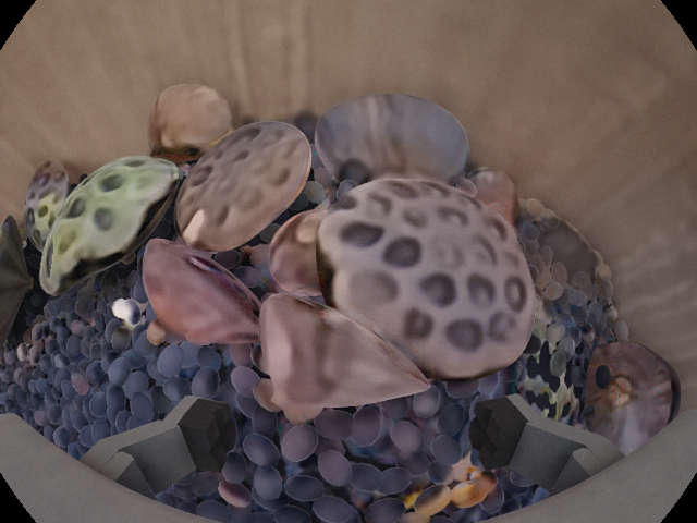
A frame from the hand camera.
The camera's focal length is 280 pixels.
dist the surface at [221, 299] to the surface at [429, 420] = 9 centimeters.
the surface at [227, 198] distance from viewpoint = 11 centimeters.
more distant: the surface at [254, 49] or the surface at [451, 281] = The surface at [254, 49].
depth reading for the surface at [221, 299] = 9 centimeters.
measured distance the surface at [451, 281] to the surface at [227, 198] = 10 centimeters.
